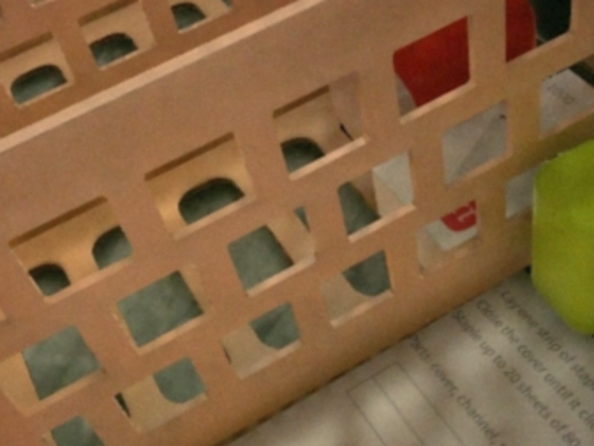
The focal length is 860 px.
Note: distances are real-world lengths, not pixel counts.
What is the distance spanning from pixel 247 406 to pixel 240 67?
0.08 metres

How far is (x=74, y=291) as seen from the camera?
0.13 m

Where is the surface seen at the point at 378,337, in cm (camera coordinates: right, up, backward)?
(1.7, -2.4, -17.6)

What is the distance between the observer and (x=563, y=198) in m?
0.15

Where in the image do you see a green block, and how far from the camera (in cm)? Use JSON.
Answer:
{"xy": [587, 238], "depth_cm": 14.8}

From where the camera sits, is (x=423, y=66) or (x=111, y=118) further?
(x=423, y=66)

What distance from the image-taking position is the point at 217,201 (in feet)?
0.74

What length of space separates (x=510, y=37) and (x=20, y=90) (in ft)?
0.51

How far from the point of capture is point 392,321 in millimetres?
174

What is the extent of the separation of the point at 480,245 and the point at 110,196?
82 mm

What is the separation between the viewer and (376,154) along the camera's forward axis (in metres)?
0.14

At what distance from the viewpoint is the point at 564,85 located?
0.653ft

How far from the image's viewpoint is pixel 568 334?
17.1 cm

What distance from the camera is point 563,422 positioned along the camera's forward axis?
15.8 cm

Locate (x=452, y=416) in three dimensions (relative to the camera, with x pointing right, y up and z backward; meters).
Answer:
(0.030, -0.037, -0.163)

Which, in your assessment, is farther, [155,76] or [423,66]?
[423,66]

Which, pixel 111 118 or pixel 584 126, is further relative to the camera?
pixel 584 126

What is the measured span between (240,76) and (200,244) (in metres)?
0.03
